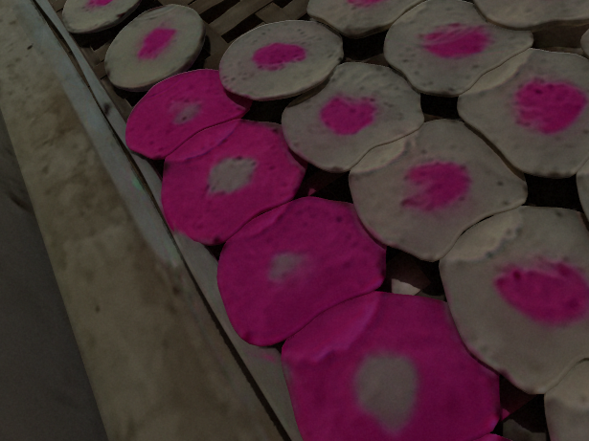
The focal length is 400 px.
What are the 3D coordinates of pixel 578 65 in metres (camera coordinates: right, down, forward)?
(0.147, -0.080, 0.207)

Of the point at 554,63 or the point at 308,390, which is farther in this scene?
the point at 554,63

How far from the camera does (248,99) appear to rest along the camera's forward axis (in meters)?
0.254

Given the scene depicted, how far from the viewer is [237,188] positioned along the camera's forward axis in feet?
0.731

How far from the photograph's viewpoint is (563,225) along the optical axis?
17.6 cm

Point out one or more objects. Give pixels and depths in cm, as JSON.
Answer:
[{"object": "cracker", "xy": [528, 122], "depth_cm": 19.7}]

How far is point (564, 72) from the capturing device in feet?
0.678

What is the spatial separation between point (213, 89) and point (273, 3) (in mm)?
97

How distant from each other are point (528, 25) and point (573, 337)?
0.553 feet

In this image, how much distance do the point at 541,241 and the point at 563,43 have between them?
12.8 cm

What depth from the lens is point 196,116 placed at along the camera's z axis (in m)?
0.254

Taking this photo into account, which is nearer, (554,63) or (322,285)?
(322,285)

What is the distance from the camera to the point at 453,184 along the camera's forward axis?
0.193 metres

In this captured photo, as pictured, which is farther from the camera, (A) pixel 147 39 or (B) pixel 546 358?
(A) pixel 147 39

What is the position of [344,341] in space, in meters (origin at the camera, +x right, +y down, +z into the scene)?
(0.022, 0.053, 0.174)

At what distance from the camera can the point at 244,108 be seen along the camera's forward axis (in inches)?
9.88

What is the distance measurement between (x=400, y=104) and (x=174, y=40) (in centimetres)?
17.8

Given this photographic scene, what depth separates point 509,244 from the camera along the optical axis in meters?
0.176
